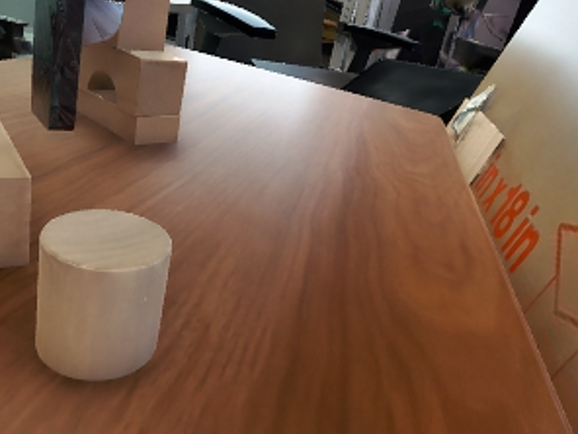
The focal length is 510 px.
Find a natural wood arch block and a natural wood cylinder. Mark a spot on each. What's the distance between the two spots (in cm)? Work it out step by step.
Natural wood arch block: pixel (151, 90), depth ≈ 25.8 cm
Natural wood cylinder: pixel (114, 272), depth ≈ 10.5 cm
Offset across the image ≈ 8.2 cm
Depth offset = 25.8 − 10.5 = 15.3 cm
Distance = √(offset across the image² + depth offset²) = √(8.2² + 15.3²) = 17.4 cm
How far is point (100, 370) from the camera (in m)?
0.115
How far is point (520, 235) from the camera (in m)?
0.282
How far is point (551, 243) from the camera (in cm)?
24.6
